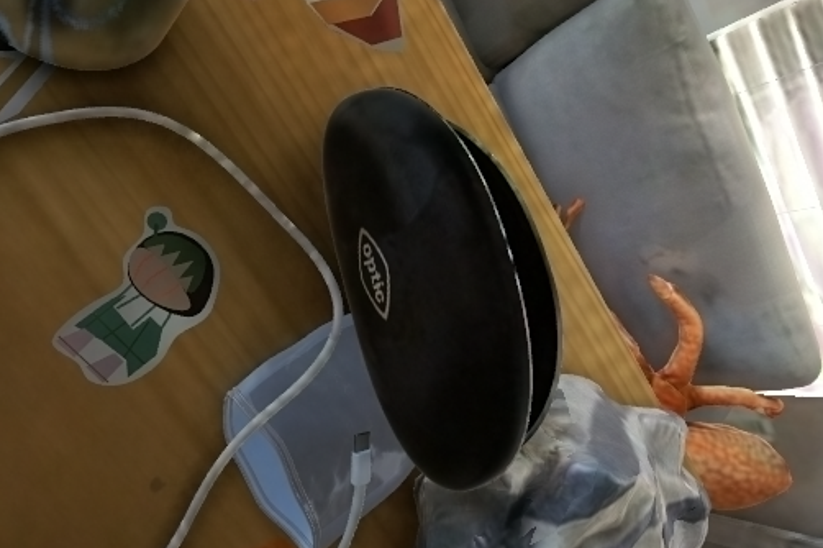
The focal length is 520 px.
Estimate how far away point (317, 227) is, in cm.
23.7
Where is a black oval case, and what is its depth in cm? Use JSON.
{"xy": [430, 355], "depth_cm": 17.4}
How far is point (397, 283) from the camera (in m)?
0.18
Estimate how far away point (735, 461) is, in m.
0.91
